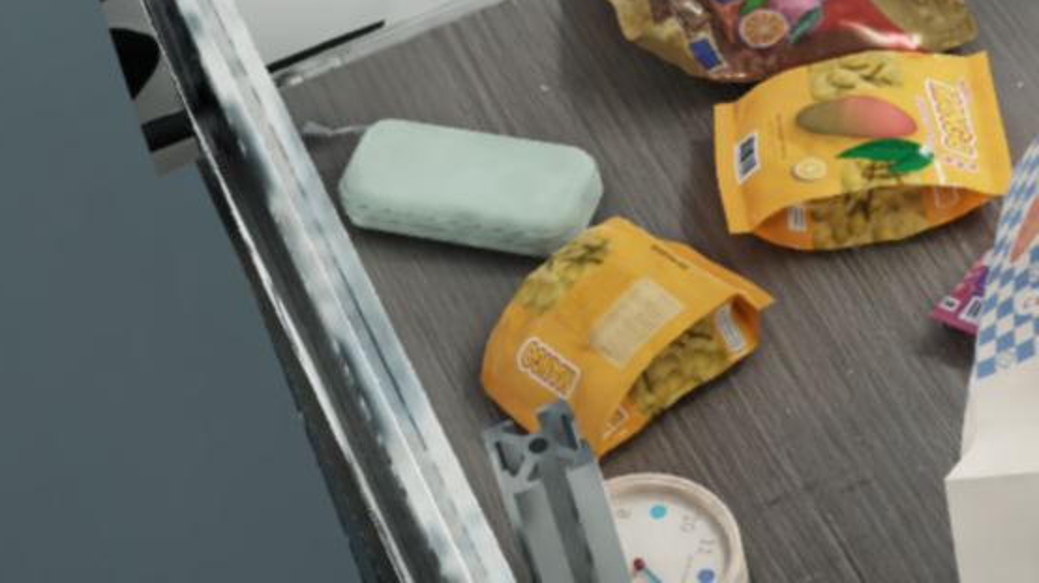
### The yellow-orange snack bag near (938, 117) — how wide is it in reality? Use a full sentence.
The real-world width of the yellow-orange snack bag near (938, 117) is close to 0.13m.

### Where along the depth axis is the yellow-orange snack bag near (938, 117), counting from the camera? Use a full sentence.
The image puts the yellow-orange snack bag near (938, 117) at a depth of 2.52m.

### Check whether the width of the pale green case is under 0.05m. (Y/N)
N

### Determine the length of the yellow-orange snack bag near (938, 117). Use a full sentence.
Measured along its longest side, the yellow-orange snack bag near (938, 117) is about 0.18m.

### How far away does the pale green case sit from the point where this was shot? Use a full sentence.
Looking through the camera, the pale green case is about 2.63m away.

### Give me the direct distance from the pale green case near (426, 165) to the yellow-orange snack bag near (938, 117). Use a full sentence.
In the real scene, the pale green case near (426, 165) and the yellow-orange snack bag near (938, 117) are separated by 0.34m, point to point.

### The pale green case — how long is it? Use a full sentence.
The longest side of the pale green case is approximately 0.17m.

